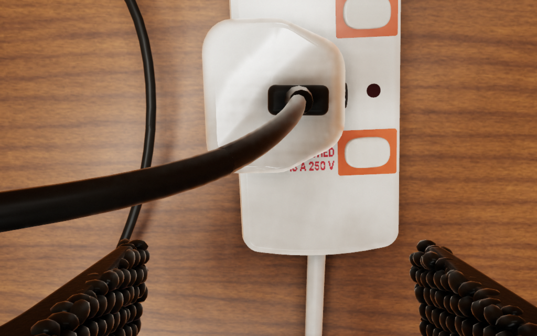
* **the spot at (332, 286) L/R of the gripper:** Right
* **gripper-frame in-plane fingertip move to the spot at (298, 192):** Right 0.9 centimeters, then down 2.4 centimeters
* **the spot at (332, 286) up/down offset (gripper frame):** Down 8.3 centimeters
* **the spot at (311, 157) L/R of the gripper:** Right
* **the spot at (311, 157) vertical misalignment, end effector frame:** Up 0.3 centimeters
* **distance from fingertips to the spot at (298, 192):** 7.2 centimeters
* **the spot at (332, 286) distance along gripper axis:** 7.5 centimeters
